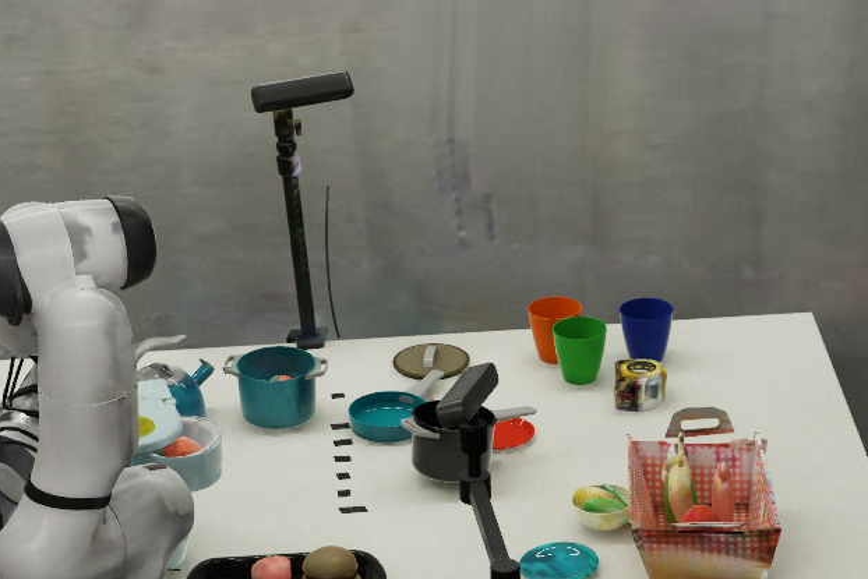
distance from camera to the tape measure (m)? -> ~4.92 m
Looking at the tape measure, how wide is it (m)? -> ~0.08 m
Give the depth of the teal plate relative to the camera. (Unit: m) -> ~4.56 m
